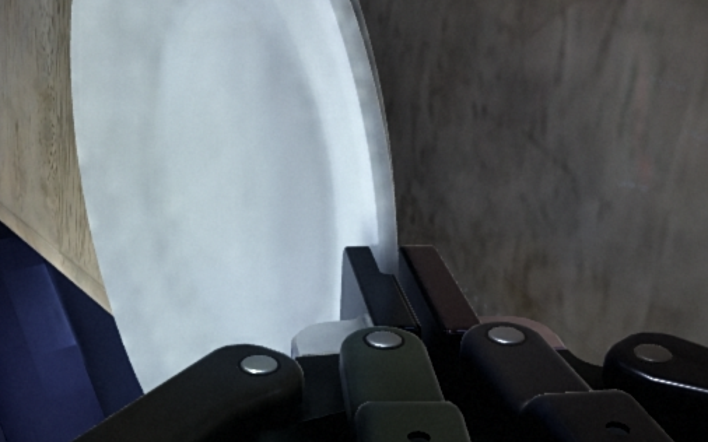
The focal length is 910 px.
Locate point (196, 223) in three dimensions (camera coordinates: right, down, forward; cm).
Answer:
(-4.4, 0.1, 25.3)

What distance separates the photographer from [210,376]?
0.114 m

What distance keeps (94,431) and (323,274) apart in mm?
101

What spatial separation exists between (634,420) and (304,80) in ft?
0.364

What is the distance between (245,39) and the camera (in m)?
0.210

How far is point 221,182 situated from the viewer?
23.4cm

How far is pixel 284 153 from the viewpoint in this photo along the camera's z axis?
20.4 cm

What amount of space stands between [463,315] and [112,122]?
171 mm

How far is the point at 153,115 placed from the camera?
26.5 cm

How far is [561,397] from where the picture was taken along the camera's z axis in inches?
4.13

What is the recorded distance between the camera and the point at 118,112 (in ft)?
0.902

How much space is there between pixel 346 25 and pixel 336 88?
20 millimetres

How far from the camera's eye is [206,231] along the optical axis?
248mm

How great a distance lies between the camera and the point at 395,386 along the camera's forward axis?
115mm

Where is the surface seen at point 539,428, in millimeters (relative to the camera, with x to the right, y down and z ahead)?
(21, 23, 104)

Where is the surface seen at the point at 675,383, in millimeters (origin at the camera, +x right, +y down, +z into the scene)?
(40, 21, 120)

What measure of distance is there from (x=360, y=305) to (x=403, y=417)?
0.049 meters

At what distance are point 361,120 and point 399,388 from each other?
5.5cm
